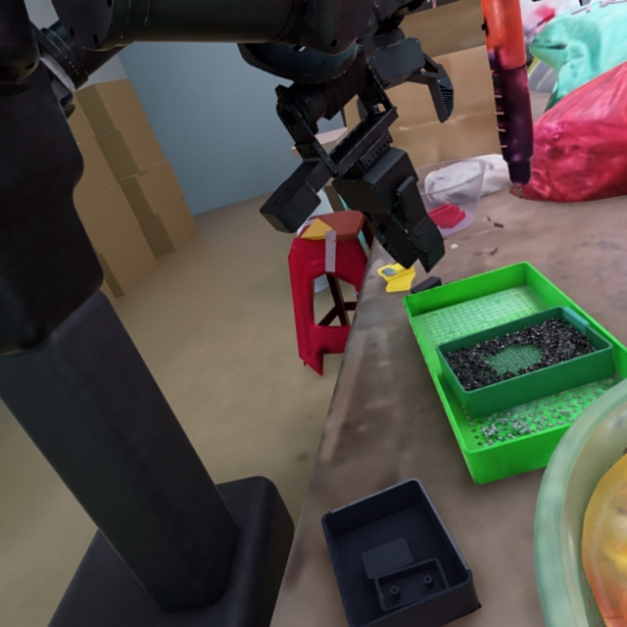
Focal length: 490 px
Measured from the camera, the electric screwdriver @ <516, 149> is 53.9 cm away.
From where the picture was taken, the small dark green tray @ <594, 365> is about 37.4 cm away.
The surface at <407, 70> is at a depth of 71.9 cm.
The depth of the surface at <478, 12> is 97.1 cm.
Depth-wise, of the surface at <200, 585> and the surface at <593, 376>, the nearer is the surface at <593, 376>.
